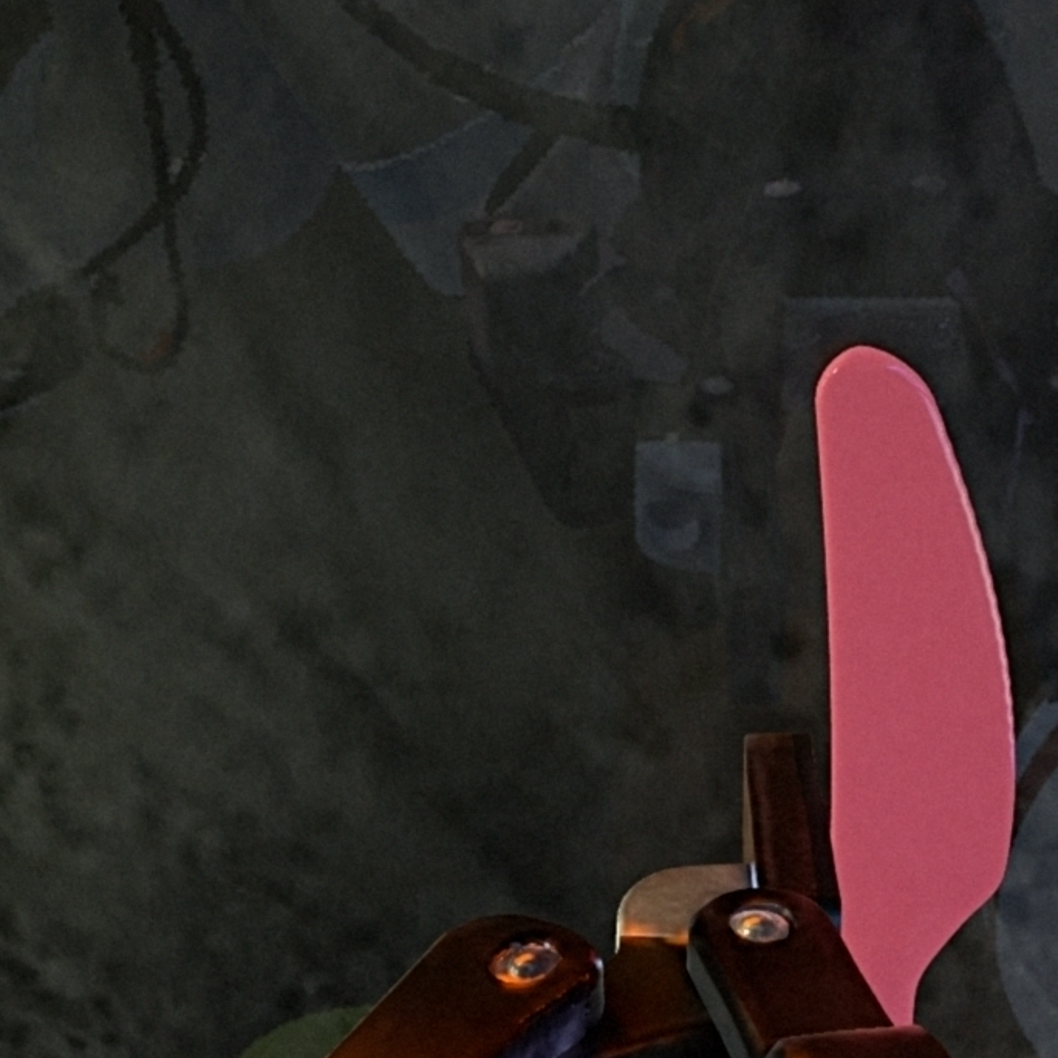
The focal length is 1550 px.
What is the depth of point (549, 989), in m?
0.114
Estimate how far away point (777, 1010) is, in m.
0.110
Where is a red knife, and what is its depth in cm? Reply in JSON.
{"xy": [931, 772], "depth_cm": 18.1}
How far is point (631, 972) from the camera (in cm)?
12.5
